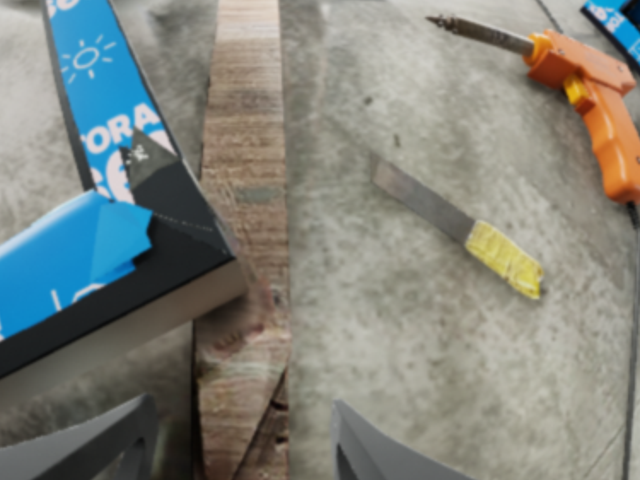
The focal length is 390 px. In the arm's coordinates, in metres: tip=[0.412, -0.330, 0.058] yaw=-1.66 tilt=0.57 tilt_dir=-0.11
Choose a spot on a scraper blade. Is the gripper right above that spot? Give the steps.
Scraper blade: pixel (410, 192)
Where the gripper would land: (247, 406)
Offset right in the picture ≈ 0.081 m
Offset up in the picture ≈ 0.102 m
Picture right, in the arm's axes = (cos(yaw), sin(yaw)) = (cos(-1.66), sin(-1.66)) = (-0.089, -0.996)
Picture up, in the arm's axes = (-sin(yaw), cos(yaw)) = (0.996, -0.089)
Move = offset right · picture right + offset up · picture up = 0.081 · (-0.089, -0.996) + 0.102 · (0.996, -0.089) = (0.094, -0.090) m
Goal = tip + move = (0.412, -0.330) + (0.094, -0.090) = (0.506, -0.420) m
Distance to move = √(0.094² + (-0.090)²) = 0.130 m
Lined up (within 0.02 m)? 0.130 ≥ 0.02, so no
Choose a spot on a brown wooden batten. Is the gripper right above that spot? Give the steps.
Brown wooden batten: pixel (236, 132)
Where the gripper would land: (247, 406)
Offset right in the picture ≈ -0.008 m
Offset up in the picture ≈ 0.118 m
Picture right, in the arm's axes = (cos(yaw), sin(yaw)) = (cos(-1.66), sin(-1.66)) = (-0.089, -0.996)
Picture up, in the arm's axes = (-sin(yaw), cos(yaw)) = (0.996, -0.089)
Move = offset right · picture right + offset up · picture up = -0.008 · (-0.089, -0.996) + 0.118 · (0.996, -0.089) = (0.118, -0.003) m
Goal = tip + move = (0.412, -0.330) + (0.118, -0.003) = (0.530, -0.333) m
Distance to move = √(0.118² + (-0.003)²) = 0.118 m
Lined up (within 0.02 m)? 0.118 ≥ 0.02, so no
